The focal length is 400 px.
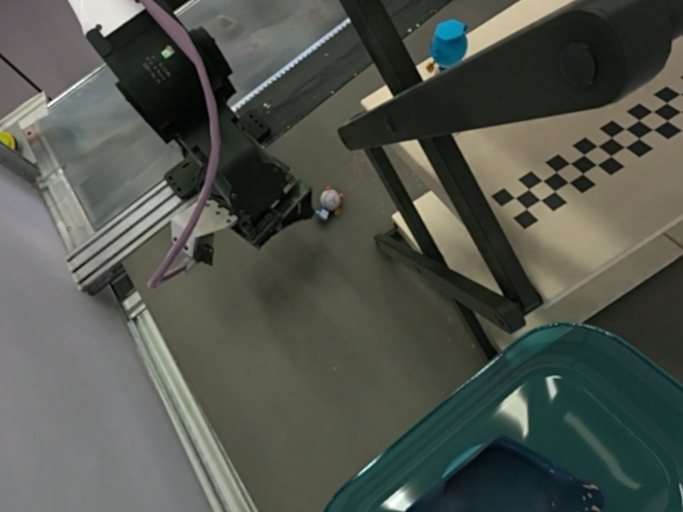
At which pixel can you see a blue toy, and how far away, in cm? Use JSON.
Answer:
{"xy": [448, 34], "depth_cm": 32.1}

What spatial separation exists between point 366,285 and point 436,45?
30.5 cm

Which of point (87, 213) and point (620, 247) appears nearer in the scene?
point (620, 247)

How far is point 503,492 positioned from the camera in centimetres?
40.0

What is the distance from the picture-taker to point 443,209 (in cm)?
53.7

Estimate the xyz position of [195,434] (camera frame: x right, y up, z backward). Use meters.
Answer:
(-0.201, -0.247, -0.538)

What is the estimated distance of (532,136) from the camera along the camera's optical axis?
320 millimetres

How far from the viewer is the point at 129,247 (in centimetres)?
67.7

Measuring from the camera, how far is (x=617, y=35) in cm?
8.5

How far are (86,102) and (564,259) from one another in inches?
39.68

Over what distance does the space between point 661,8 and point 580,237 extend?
0.217 meters

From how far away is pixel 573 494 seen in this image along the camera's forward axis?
372mm

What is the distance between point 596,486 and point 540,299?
8.51 inches

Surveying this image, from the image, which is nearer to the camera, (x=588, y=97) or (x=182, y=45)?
(x=588, y=97)

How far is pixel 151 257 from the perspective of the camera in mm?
661

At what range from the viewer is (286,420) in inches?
19.29

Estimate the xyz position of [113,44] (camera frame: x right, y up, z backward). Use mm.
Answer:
(-175, 161, -312)

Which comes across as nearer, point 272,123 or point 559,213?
point 559,213
